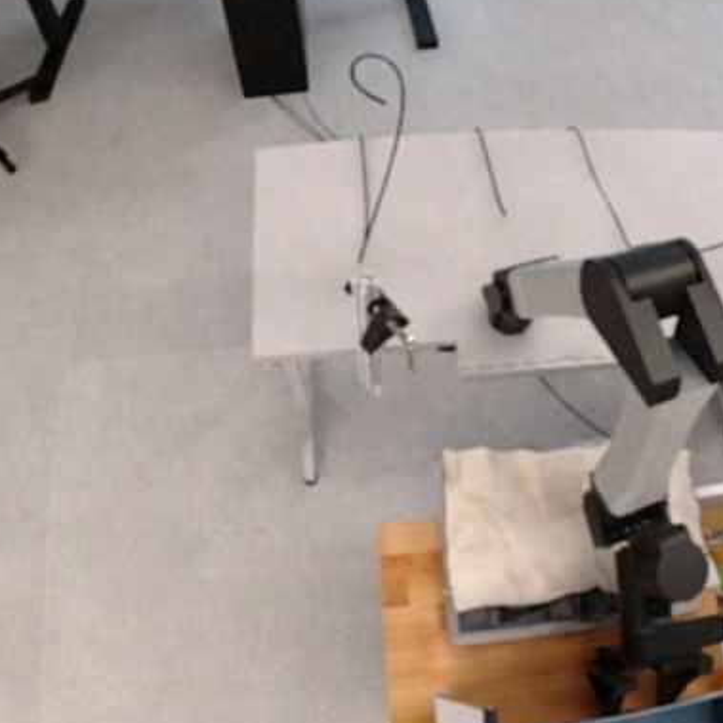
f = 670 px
Is point (14, 706) at a shallower depth than point (641, 474)?
no

Please report the distance between the lens and point (273, 98).
around 1.86 m

Which one is closer to the lens, point (145, 399) or point (449, 348), in this image?
point (449, 348)

Can you estimate how far point (14, 706) is from point (145, 399)?
around 0.74 m

Depth to point (81, 426), please.
around 1.40 m

Depth of point (319, 380) from the viewer?
around 1.43 m

How distant is point (81, 426) from point (319, 380)?
around 0.55 m

